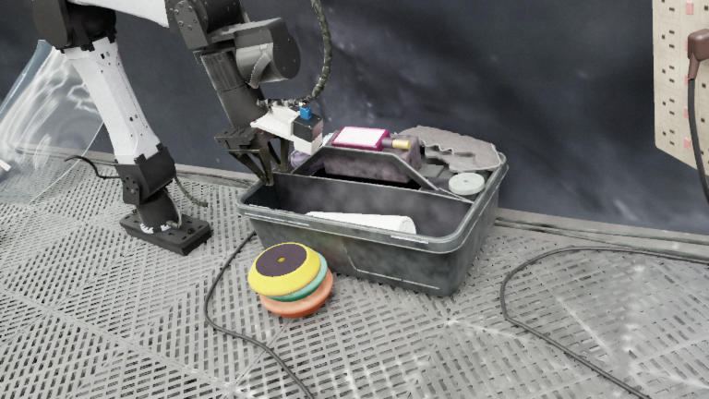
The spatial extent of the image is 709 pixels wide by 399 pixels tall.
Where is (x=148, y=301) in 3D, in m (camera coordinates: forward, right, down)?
(0.822, -0.325, 0.161)

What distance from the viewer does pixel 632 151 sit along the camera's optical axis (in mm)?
692

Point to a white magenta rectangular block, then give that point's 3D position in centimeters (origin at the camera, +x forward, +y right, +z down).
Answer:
[366,142], at (74.8, 1.8, -8.1)

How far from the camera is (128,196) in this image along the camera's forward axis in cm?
88.7

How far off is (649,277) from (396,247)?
324 mm

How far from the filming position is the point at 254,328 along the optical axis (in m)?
0.724

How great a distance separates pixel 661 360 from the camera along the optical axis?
558 mm

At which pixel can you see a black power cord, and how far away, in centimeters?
(280, 360), 64.6 centimeters

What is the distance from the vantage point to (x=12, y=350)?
30.25 inches

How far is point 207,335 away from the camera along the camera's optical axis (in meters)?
0.729

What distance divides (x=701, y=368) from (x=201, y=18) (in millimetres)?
677

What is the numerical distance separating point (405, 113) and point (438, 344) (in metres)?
0.393

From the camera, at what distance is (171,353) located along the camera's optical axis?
2.306 feet

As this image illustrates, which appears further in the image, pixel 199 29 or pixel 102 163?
pixel 102 163

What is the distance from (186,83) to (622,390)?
962mm

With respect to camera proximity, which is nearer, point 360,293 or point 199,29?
point 199,29

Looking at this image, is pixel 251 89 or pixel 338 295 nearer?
pixel 251 89

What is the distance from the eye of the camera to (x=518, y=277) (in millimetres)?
712

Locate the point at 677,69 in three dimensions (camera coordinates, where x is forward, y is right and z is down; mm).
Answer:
(531, 329, -132)

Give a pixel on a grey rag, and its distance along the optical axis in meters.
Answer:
(442, 146), 0.787 meters
